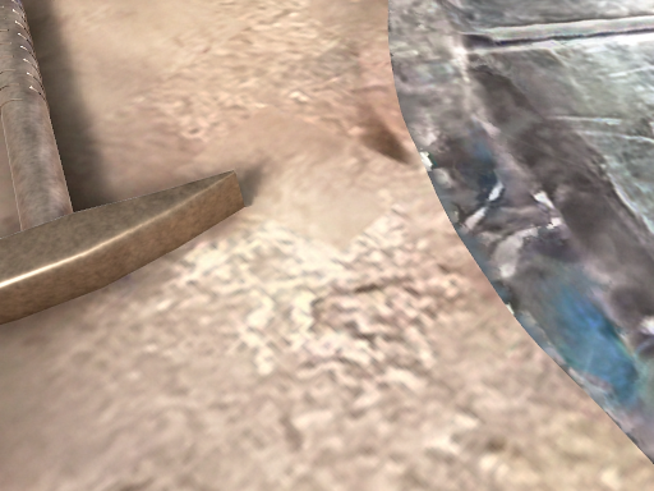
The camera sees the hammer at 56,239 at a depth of 9 inches.
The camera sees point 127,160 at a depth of 11 inches.
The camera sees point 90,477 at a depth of 8 inches.
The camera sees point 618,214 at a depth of 8 inches.
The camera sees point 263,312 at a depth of 9 inches.
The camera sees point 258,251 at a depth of 10 inches.
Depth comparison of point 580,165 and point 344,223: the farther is point 344,223.
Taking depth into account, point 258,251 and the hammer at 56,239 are 3 inches apart.
